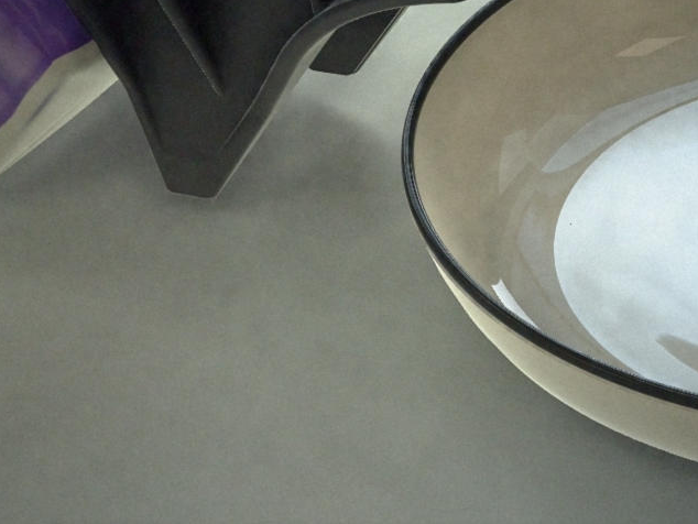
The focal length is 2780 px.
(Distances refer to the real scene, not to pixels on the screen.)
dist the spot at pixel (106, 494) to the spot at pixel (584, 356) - 9.5 cm
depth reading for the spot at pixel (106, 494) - 50.8 cm
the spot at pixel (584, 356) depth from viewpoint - 47.2 cm
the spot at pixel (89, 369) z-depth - 54.0 cm
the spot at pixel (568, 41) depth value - 58.4 cm
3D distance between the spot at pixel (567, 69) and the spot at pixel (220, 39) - 8.4 cm
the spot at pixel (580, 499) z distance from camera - 49.6 cm
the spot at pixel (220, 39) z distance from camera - 53.8 cm
